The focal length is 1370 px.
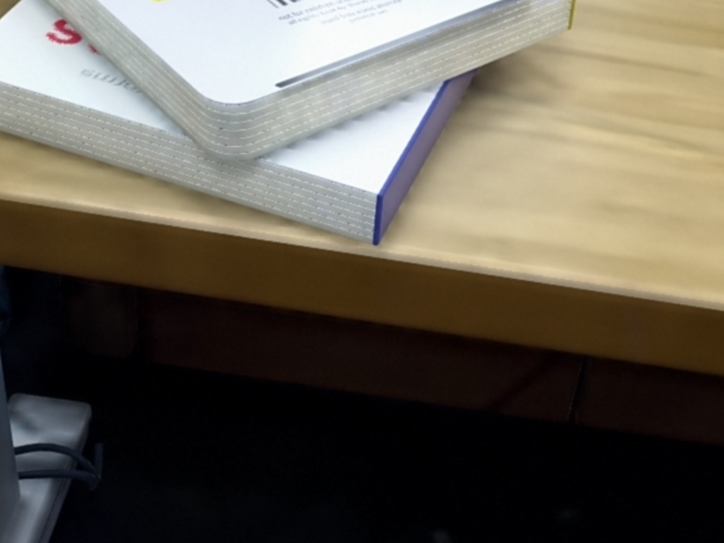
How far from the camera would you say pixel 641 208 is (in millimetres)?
273

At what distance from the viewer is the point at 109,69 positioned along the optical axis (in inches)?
10.69

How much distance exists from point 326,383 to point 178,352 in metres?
0.157

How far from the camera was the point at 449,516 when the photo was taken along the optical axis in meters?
1.341

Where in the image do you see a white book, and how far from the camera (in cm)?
[356,170], 25.4 cm

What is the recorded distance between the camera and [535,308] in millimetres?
261

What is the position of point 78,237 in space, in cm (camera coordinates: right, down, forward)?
(-5.4, -0.6, 26.6)

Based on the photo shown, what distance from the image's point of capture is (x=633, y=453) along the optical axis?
55.81 inches

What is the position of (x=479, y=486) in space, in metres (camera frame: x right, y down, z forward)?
(0.118, 0.217, 1.371)

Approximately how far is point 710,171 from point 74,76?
13.1cm

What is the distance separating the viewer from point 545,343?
0.267 meters

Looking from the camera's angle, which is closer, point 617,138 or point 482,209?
point 482,209

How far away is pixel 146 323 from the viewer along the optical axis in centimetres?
141.4

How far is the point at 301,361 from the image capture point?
141.8 centimetres

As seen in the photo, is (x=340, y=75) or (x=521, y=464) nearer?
(x=340, y=75)

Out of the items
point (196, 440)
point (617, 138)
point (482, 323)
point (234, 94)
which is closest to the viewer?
point (234, 94)

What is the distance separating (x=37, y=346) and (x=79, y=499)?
0.704 feet

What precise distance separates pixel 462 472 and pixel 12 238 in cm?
114.7
